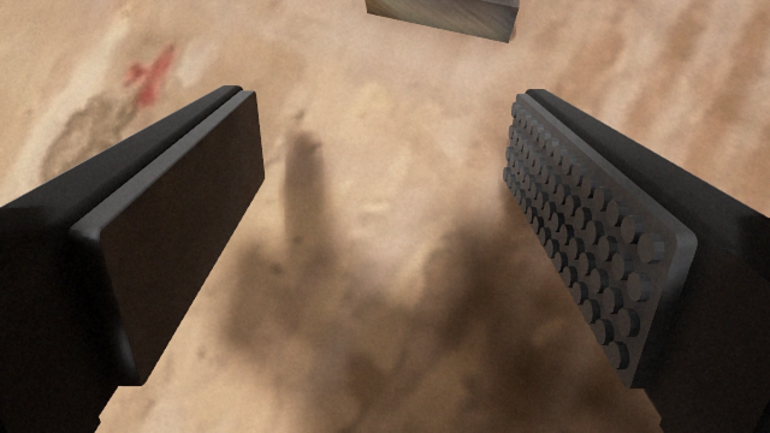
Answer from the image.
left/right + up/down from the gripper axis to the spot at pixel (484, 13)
The in-plane displacement from the gripper axis to the spot at pixel (484, 13) amounts to 2.8 centimeters right and 2.2 centimeters up.
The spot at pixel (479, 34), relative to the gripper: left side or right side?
The lateral correction needed for the spot at pixel (479, 34) is to the right.
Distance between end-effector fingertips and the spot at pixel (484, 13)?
From the end effector fingertips to the spot at pixel (484, 13) it is 5.1 centimeters.
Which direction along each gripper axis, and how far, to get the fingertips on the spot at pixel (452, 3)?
The TCP reaches the spot at pixel (452, 3) after a tool-frame translation of 1.9 centimeters right, 2.5 centimeters up and 3.8 centimeters forward.
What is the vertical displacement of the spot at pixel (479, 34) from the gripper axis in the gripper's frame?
In the eye-in-hand camera, the up/down gap between the gripper's aim and the spot at pixel (479, 34) is 1.6 centimeters up.
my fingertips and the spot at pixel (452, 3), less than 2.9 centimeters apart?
no
